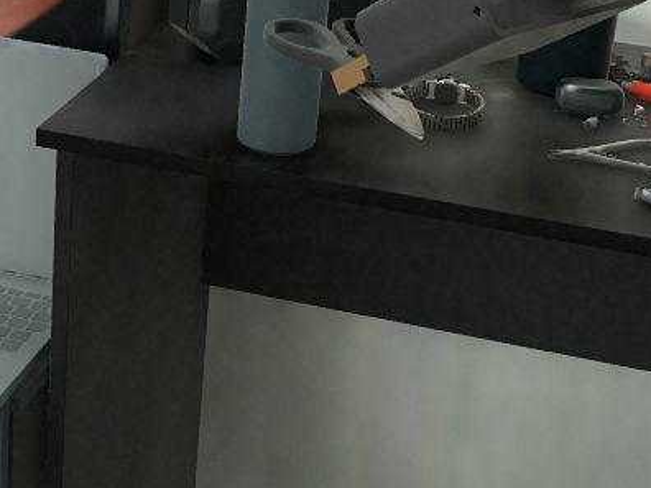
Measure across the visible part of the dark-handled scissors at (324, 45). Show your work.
True size ≈ 5.6 cm
Opposite edges: (268, 45), (357, 45)
Size in pixels = 357 − 268 = 89 px
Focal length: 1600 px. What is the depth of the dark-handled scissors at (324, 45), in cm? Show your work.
Distance from the camera = focal length × true size / size in pixels = 1600 × 5.6 / 89 = 100.7 cm
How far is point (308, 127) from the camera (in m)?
1.234
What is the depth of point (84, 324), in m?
1.375
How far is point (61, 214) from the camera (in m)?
1.295
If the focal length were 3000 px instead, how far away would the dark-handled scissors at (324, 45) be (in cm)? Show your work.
Distance from the camera = focal length × true size / size in pixels = 3000 × 5.6 / 89 = 188.8 cm
